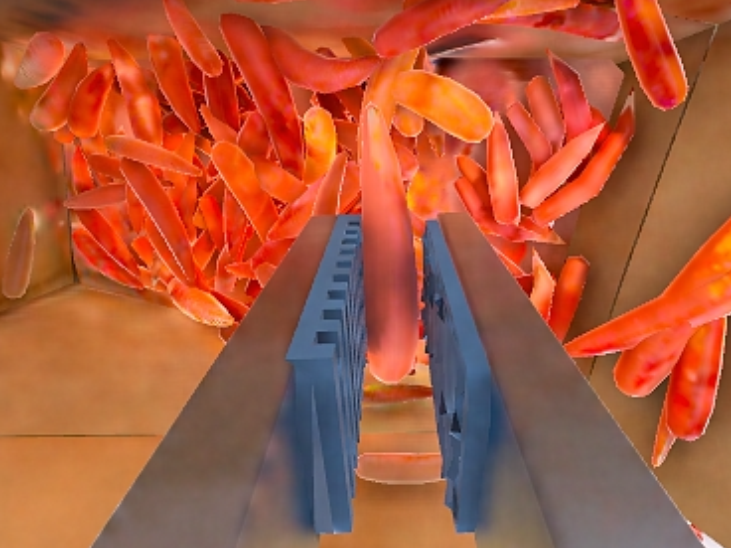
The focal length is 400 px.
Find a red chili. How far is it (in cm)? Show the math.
Location: (396, 308)
Edge pixels: (385, 125), (394, 383)
Size in pixels = √((394 - 385)² + (383 - 125)²) = 258 px
Real size ≈ 4.7 cm
Depth = focal length · real size / size in pixels = 400 · 4.7 / 258 = 7.3 cm
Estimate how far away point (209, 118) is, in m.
0.16
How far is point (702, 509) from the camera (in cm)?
11.0
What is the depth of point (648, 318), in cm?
10.2
